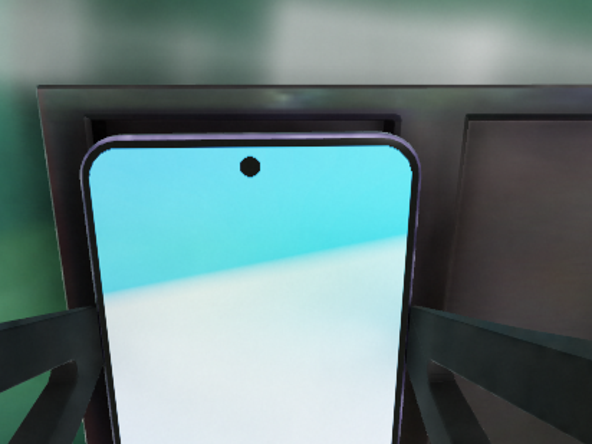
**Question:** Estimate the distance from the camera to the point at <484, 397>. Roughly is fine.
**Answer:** Approximately 6 in.

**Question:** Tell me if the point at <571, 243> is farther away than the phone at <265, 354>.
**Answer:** Yes.

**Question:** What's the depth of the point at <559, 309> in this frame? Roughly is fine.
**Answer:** Depth: 5 in.

